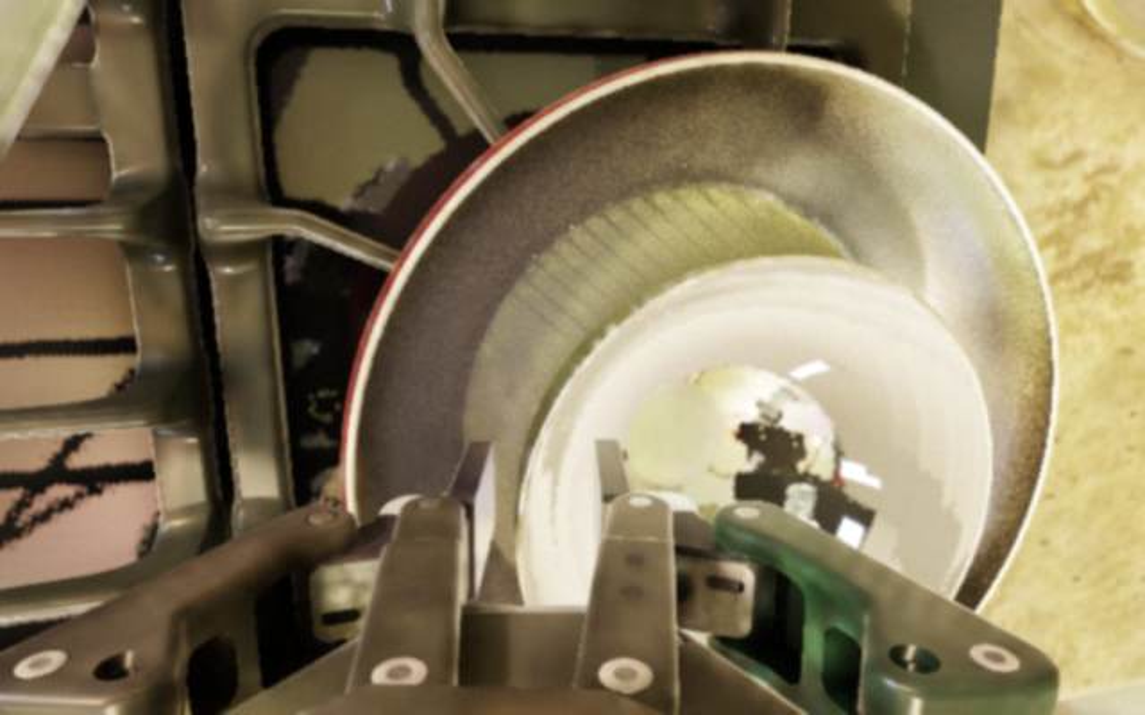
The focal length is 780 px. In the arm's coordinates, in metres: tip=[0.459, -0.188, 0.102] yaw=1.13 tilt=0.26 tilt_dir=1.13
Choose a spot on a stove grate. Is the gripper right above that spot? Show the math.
Stove grate: at (145, 122)
Spot straight below the gripper: (535, 464)
Error right in the picture ≈ -0.094 m
Error up in the picture ≈ 0.087 m
Picture right, in the arm's axes = (cos(yaw), sin(yaw)) = (cos(1.13), sin(1.13)) = (0.427, 0.904)
Picture up, in the arm's axes = (-sin(yaw), cos(yaw)) = (-0.904, 0.427)
Move = error right * picture right + error up * picture up = -0.094 * (0.427, 0.904) + 0.087 * (-0.904, 0.427) = (-0.119, -0.048) m
New position = tip + move = (0.459, -0.188) + (-0.119, -0.048) = (0.340, -0.236) m
Distance to move = sqrt((-0.119)^2 + (-0.048)^2) = 0.128 m
Lined up (within 0.02 m)? 0.128 >= 0.02, so no
